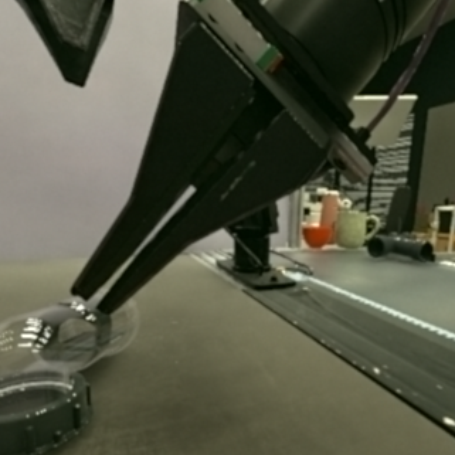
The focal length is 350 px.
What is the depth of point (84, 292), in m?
0.093
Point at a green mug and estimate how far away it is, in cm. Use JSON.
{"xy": [345, 228], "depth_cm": 98.1}
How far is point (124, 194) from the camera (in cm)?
78.4
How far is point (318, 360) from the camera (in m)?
0.293
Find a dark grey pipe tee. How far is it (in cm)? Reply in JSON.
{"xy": [399, 243], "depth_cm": 84.5}
